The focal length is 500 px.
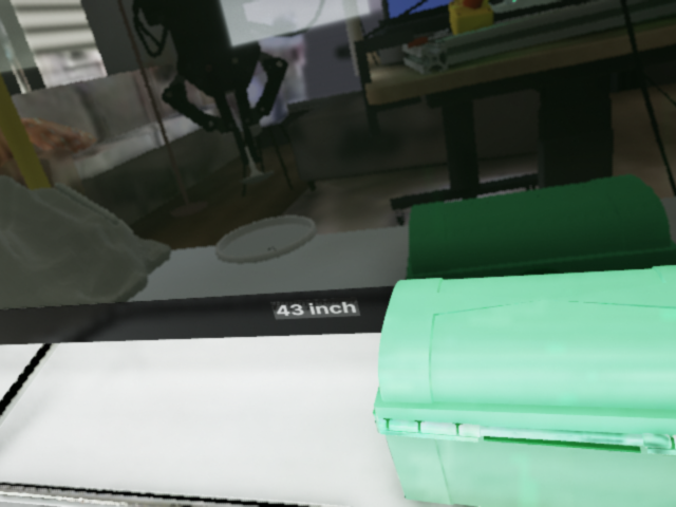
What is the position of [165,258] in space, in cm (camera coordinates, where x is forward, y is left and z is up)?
(30.5, 10.7, -0.3)

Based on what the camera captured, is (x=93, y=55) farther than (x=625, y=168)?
Yes

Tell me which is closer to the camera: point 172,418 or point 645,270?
point 645,270

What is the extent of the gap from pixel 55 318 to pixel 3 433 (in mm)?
88

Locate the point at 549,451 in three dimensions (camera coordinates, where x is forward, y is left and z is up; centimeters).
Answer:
(19.7, -8.2, -7.7)

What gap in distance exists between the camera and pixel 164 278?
313 millimetres

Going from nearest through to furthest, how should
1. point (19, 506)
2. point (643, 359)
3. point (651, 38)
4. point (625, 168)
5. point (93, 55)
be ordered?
1. point (643, 359)
2. point (651, 38)
3. point (625, 168)
4. point (93, 55)
5. point (19, 506)

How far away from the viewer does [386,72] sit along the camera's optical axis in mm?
226

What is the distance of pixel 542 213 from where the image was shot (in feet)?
0.79

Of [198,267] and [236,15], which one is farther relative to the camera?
[198,267]

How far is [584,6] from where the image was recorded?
0.653 ft

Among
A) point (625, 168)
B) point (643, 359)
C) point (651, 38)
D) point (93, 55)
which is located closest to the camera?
point (643, 359)

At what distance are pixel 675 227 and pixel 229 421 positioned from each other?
262 mm

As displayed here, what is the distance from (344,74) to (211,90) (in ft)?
0.23

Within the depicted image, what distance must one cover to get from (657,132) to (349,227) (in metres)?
0.14

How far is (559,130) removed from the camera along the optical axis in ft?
0.73

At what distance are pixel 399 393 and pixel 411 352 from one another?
0.058 ft

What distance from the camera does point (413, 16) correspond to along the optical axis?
0.700ft

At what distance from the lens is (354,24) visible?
8.65 inches

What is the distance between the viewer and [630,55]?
0.20 m

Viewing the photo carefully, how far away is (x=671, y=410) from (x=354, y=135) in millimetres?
168

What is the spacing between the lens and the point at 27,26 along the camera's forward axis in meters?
0.25

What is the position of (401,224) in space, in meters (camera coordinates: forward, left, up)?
(0.260, -0.033, 0.015)
